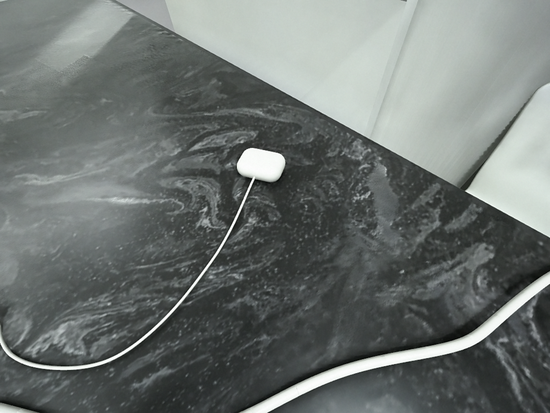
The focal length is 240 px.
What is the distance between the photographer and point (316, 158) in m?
0.338

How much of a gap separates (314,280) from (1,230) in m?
0.367

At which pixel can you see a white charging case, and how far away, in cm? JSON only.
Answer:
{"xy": [271, 168], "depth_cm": 29.9}

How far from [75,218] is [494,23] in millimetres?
662

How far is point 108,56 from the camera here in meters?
0.556

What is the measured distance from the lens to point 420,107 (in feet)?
1.662

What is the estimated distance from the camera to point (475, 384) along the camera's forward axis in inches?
7.36

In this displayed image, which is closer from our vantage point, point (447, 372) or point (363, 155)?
point (447, 372)

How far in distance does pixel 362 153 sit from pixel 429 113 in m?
0.291

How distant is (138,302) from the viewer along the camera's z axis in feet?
0.758

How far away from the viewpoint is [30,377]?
199mm

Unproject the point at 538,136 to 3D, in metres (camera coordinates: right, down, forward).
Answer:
(0.569, -0.150, 0.520)

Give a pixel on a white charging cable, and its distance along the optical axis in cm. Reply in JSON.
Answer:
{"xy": [73, 367], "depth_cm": 19.9}

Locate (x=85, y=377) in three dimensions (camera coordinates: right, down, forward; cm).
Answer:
(-15.6, 14.0, 19.8)

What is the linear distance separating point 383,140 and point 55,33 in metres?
0.913

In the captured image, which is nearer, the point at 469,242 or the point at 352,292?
the point at 352,292

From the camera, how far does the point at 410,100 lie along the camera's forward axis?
1.657 ft

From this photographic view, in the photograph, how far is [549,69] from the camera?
439 millimetres
